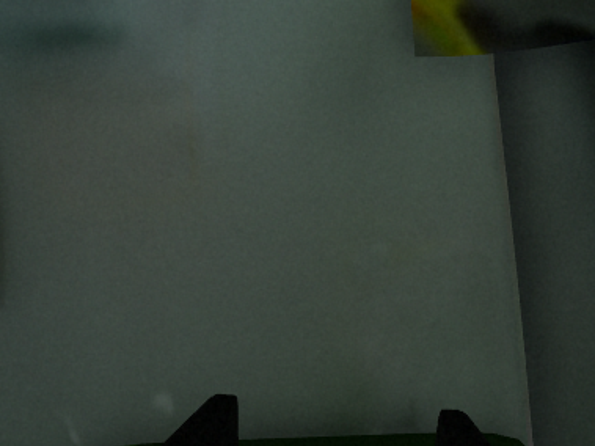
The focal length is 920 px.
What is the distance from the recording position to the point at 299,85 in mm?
172

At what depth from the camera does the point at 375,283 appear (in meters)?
0.176

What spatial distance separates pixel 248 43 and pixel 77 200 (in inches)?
1.78

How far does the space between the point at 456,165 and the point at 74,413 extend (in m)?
0.091

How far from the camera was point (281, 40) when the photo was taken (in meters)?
0.171

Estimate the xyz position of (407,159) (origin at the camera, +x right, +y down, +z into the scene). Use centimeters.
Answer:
(2.1, -1.2, 17.1)

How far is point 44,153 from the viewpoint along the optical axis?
18.0 cm

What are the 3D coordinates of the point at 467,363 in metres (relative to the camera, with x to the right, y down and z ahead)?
(0.033, 0.027, 0.176)

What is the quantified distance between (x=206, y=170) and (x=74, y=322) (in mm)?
41

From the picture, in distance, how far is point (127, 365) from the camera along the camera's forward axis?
0.607ft

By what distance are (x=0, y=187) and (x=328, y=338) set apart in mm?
70

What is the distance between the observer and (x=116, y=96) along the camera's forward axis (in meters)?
0.177

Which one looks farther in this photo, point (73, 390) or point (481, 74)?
point (73, 390)

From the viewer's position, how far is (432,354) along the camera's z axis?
0.176 m

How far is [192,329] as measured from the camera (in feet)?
0.597

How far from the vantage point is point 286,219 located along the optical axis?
17.6cm

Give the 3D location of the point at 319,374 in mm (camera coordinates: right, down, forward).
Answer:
(4, 30, 180)
